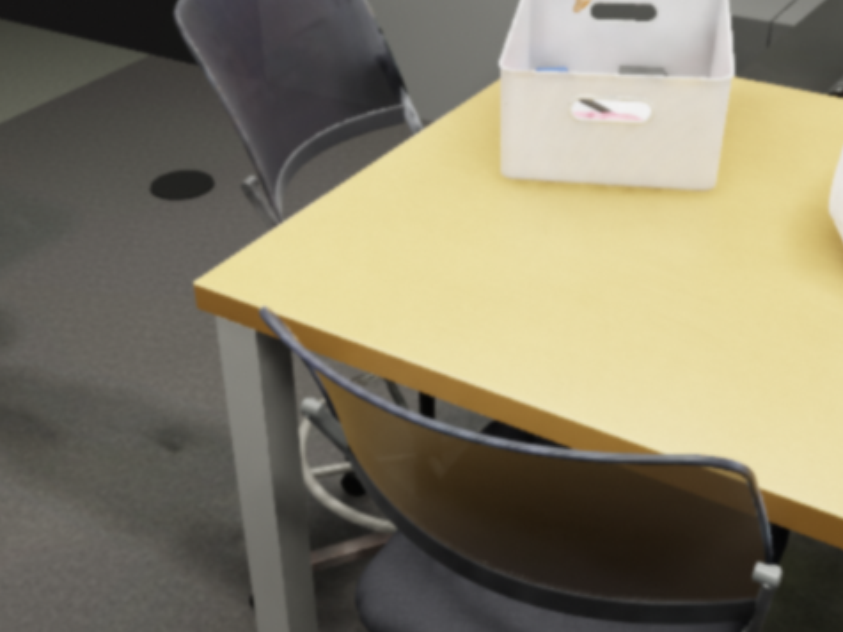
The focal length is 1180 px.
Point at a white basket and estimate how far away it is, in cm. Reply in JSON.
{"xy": [543, 29], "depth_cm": 180.1}
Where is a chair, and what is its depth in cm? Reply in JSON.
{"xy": [540, 526], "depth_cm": 106.4}
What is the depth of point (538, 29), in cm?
180.2
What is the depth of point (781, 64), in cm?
199.8
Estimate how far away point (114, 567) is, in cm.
239.0
